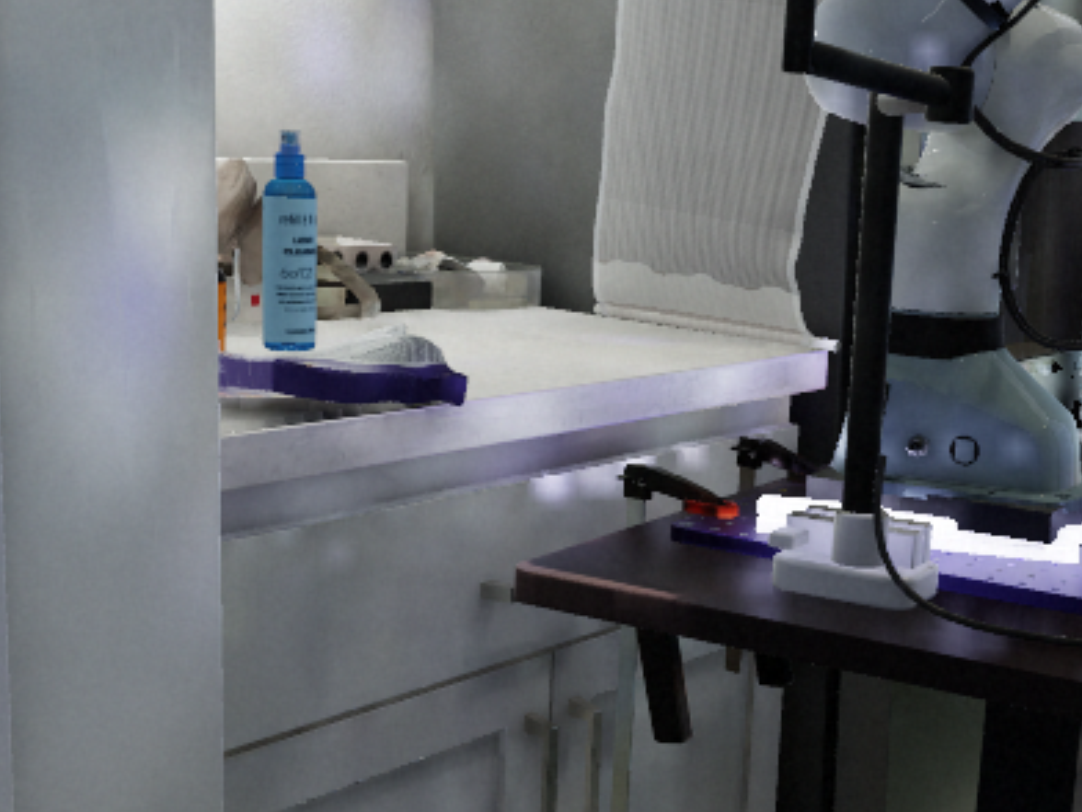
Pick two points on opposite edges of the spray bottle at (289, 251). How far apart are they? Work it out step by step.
Physical size ≈ 15.6 cm
Opposite edges: (289, 177), (289, 350)
Size in the image = 350 - 177 = 173 px
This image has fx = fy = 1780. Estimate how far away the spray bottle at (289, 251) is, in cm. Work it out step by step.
Distance = focal length * physical size / size in the image = 1780 * 15.6 / 173 = 160.5 cm
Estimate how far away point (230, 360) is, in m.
1.322
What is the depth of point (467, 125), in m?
2.164
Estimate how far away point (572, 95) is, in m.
2.058
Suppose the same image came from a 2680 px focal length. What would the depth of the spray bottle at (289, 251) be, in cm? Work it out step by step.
Distance = focal length * physical size / size in the image = 2680 * 15.6 / 173 = 241.7 cm
